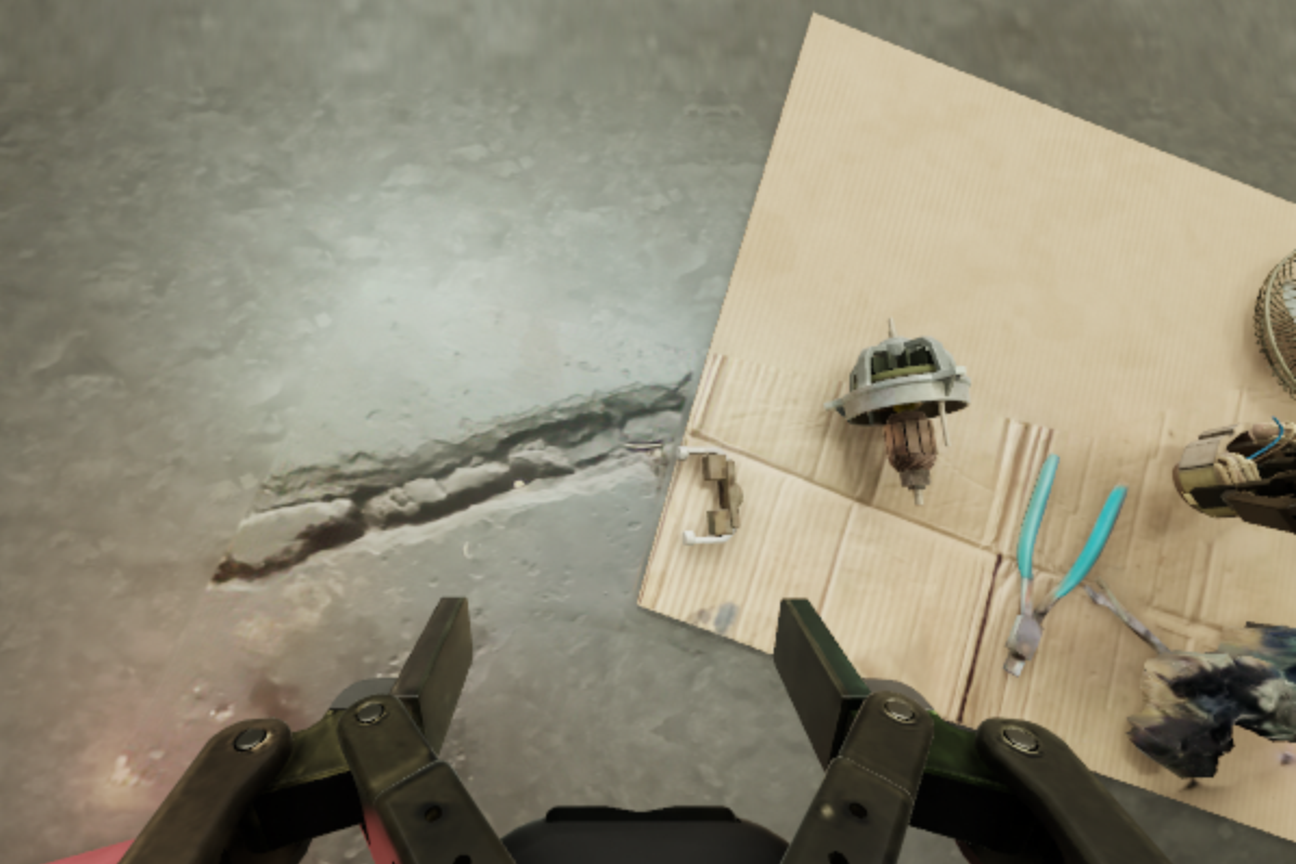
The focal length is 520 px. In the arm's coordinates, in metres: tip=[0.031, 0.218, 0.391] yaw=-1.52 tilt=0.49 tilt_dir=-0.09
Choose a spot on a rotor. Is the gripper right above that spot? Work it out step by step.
Rotor: pixel (896, 373)
Going straight down, the gripper lands at: (581, 563)
Gap right in the picture ≈ 0.283 m
Gap up in the picture ≈ 0.173 m
Picture right, in the arm's axes = (cos(yaw), sin(yaw)) = (cos(-1.52), sin(-1.52)) = (0.051, -0.999)
Picture up, in the arm's axes = (-sin(yaw), cos(yaw)) = (0.999, 0.051)
Move = gap right · picture right + gap up · picture up = 0.283 · (0.051, -0.999) + 0.173 · (0.999, 0.051) = (0.187, -0.274) m
New position = tip + move = (0.031, 0.218) + (0.187, -0.274) = (0.218, -0.056) m
Distance to move = √(0.187² + (-0.274)²) = 0.332 m
Lined up (within 0.02 m)? 0.332 ≥ 0.02, so no
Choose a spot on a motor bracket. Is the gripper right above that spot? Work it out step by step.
Motor bracket: pixel (718, 520)
Going straight down, the gripper lands at: (581, 563)
Gap right in the picture ≈ 0.133 m
Gap up in the picture ≈ 0.041 m
Picture right, in the arm's axes = (cos(yaw), sin(yaw)) = (cos(-1.52), sin(-1.52)) = (0.051, -0.999)
Picture up, in the arm's axes = (-sin(yaw), cos(yaw)) = (0.999, 0.051)
Move = gap right · picture right + gap up · picture up = 0.133 · (0.051, -0.999) + 0.041 · (0.999, 0.051) = (0.048, -0.131) m
New position = tip + move = (0.031, 0.218) + (0.048, -0.131) = (0.079, 0.087) m
Distance to move = √(0.048² + (-0.131)²) = 0.140 m
Lined up (within 0.02 m)? 0.140 ≥ 0.02, so no
